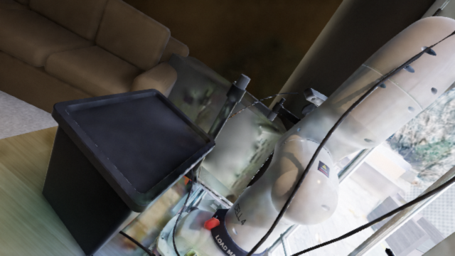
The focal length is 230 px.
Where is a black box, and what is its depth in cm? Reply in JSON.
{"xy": [96, 198], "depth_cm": 44.4}
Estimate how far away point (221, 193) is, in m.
2.049
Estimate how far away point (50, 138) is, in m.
0.666
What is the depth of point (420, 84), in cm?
30.5
